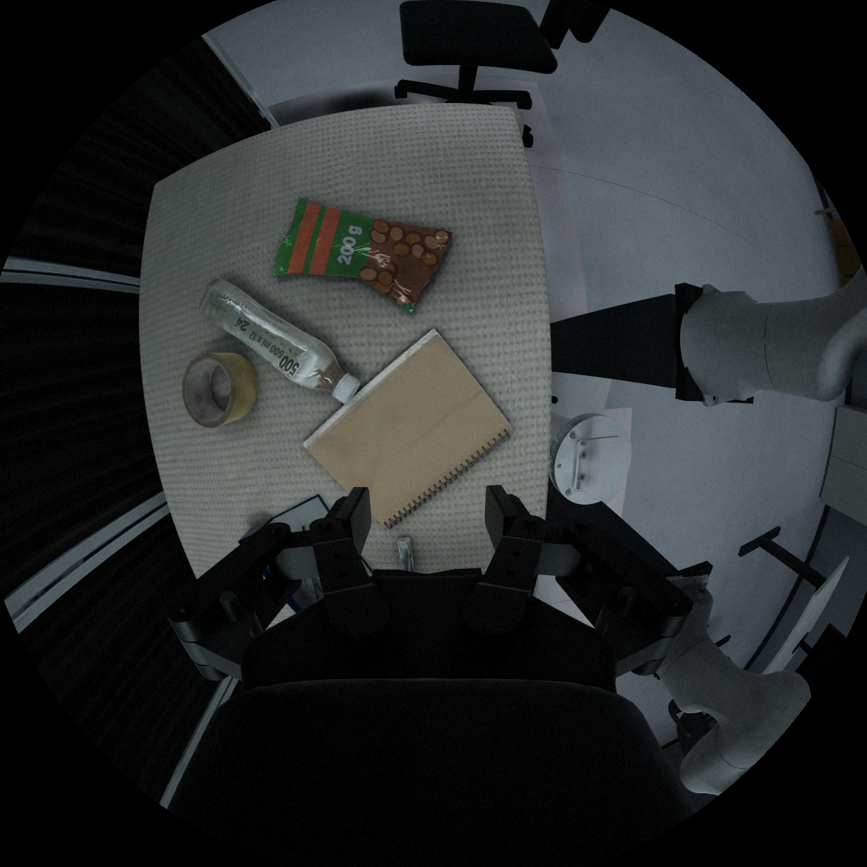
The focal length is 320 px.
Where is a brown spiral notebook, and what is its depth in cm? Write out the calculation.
Location: (441, 408)
Edges: (343, 487), (475, 380)
Size in the image = sqrt((475 - 343)^2 + (487 - 380)^2) = 170 px
Actual size ≈ 20.3 cm
Depth = focal length * actual size / size in the image = 320 * 20.3 / 170 = 38.2 cm
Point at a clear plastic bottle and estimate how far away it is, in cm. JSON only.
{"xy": [292, 360], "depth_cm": 30.6}
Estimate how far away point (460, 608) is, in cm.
6.8
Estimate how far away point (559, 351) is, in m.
0.784
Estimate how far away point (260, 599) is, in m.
0.080
